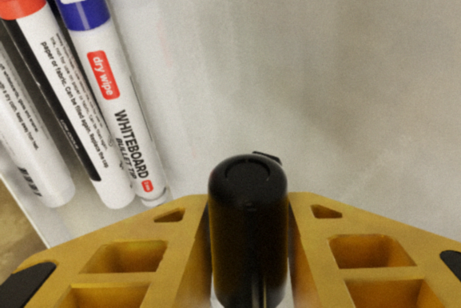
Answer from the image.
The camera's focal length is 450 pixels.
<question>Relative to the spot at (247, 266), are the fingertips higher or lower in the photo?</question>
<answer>The fingertips are higher in the photo.</answer>
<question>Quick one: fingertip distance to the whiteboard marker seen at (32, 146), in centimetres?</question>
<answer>I'd put it at 10.0 cm.</answer>
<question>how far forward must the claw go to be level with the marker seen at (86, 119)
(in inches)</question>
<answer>Still 2.9 in.</answer>
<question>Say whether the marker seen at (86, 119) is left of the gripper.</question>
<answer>Yes.</answer>
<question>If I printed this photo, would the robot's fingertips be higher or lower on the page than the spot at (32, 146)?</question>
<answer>In the photo, the robot's fingertips appear lower than the spot at (32, 146).</answer>
